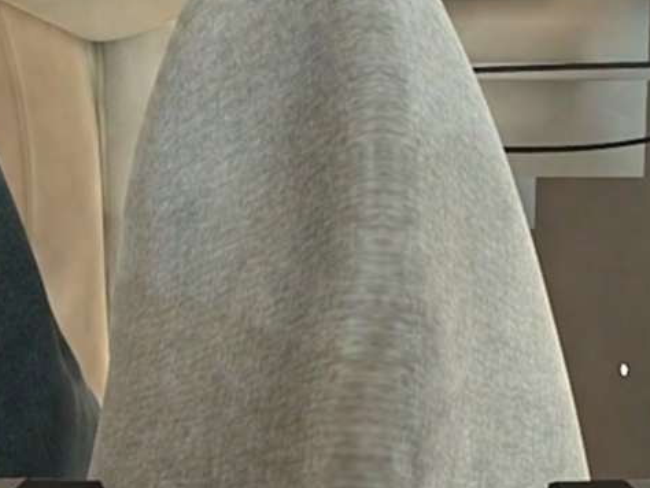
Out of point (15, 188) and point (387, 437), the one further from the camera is point (15, 188).
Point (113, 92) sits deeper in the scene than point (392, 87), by 59.5 cm.
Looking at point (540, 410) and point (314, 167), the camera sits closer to point (314, 167).
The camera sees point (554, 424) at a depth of 14.7 cm.
